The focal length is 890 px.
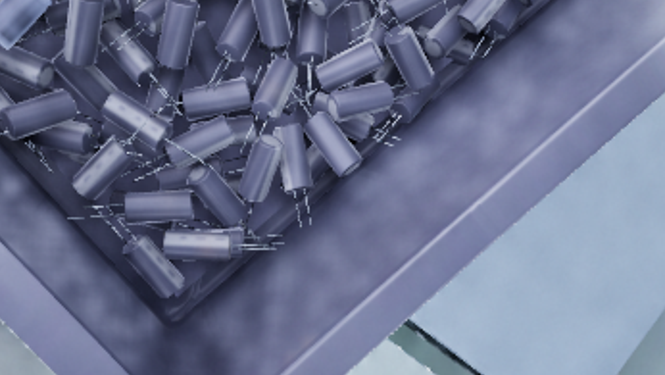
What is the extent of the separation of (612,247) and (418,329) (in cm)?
10.6

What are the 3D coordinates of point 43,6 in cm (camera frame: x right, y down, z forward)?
(-10.8, -6.7, 33.9)

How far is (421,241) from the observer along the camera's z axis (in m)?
0.275

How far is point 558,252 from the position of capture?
1.438 ft

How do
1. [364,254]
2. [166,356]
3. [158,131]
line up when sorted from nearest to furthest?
[364,254], [166,356], [158,131]

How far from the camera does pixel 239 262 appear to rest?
0.391 meters

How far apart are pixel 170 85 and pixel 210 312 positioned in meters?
0.095

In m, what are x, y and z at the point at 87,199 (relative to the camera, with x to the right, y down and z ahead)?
(-0.098, 0.005, 0.360)

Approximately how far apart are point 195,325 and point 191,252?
3.1 cm

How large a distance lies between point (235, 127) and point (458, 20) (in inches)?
4.18

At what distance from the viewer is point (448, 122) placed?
366 millimetres

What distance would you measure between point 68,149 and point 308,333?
138mm

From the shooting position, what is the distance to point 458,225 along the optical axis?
0.899ft

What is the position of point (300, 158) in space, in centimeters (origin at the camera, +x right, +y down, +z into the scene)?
(-1.3, -1.2, 37.2)

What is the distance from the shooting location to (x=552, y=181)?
28.0cm

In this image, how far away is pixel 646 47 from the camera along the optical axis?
287 millimetres

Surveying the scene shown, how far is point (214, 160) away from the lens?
372 millimetres

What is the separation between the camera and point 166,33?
0.351 metres

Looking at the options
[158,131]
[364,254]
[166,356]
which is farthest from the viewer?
[158,131]

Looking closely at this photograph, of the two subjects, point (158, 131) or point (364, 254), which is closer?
point (364, 254)

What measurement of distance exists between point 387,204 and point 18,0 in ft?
0.510
